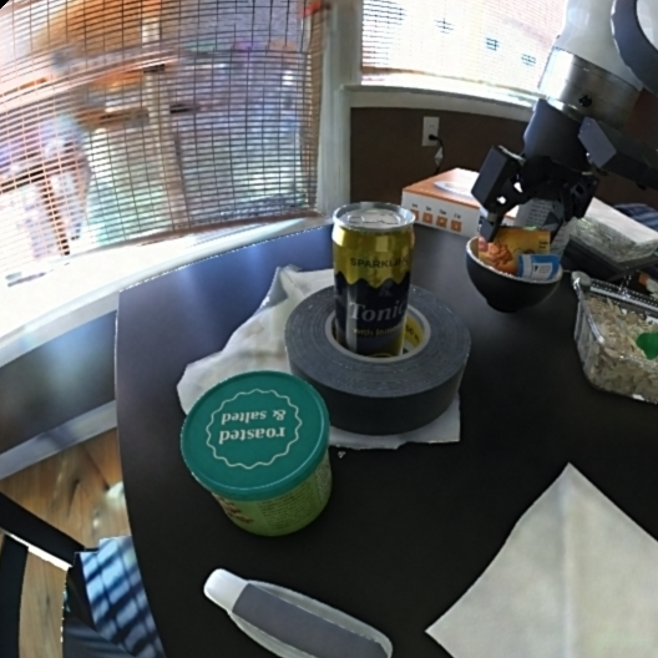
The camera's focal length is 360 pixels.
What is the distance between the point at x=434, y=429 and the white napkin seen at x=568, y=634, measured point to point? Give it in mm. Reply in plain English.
It comes to 185 mm.

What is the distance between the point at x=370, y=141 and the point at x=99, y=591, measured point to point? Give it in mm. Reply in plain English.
It comes to 1355 mm.

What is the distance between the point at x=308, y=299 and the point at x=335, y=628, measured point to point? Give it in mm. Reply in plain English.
It comes to 266 mm.

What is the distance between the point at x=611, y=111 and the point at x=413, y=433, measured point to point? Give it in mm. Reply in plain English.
It comes to 321 mm.

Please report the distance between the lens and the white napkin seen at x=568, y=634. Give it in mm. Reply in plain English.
Somewhere near 116 mm.

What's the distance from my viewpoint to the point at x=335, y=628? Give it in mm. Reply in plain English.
Around 112 mm.

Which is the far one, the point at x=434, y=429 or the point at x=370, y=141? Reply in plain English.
The point at x=370, y=141 is the farther one.

